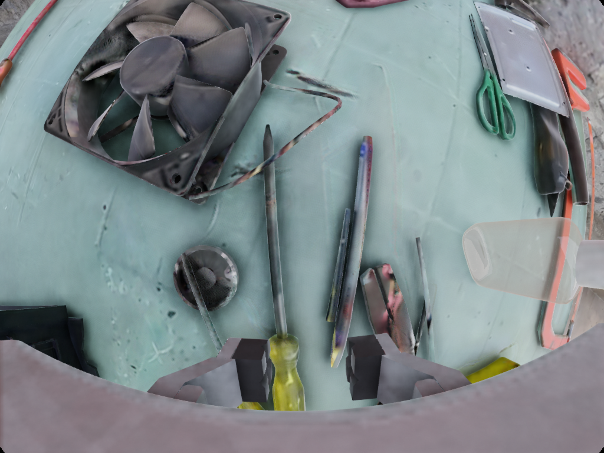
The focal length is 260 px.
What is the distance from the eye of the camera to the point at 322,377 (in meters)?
0.146

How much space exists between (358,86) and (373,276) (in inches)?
4.91

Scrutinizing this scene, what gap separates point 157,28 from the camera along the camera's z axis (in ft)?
0.391

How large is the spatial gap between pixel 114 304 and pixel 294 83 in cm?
18.7

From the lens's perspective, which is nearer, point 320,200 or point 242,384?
point 242,384

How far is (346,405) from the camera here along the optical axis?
14.7 cm

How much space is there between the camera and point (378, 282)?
0.147 metres

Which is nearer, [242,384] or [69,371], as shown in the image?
[69,371]

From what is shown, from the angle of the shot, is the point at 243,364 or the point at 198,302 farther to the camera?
the point at 198,302

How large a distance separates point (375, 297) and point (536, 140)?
8.91 inches

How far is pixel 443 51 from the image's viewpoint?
16.5 centimetres

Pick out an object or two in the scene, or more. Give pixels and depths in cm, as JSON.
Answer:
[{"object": "long narrow strip", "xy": [338, 341], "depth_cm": 13.8}, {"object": "black computer fan", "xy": [204, 44], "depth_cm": 11.1}, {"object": "pliers", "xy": [380, 323], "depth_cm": 14.1}, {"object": "grey metal cover plate", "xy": [509, 45], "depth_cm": 16.1}, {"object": "yellow screwdriver", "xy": [295, 399], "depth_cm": 12.5}, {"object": "clear bottle", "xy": [493, 251], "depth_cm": 12.5}]

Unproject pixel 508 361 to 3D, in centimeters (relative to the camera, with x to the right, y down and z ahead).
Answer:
(17.5, 11.4, 14.7)

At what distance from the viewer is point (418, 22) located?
0.164 meters

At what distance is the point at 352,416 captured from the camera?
0.034m

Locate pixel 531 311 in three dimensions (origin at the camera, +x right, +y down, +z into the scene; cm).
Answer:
(22.1, 8.2, 16.8)

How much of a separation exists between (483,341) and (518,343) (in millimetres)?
59

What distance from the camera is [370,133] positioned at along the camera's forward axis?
0.154m
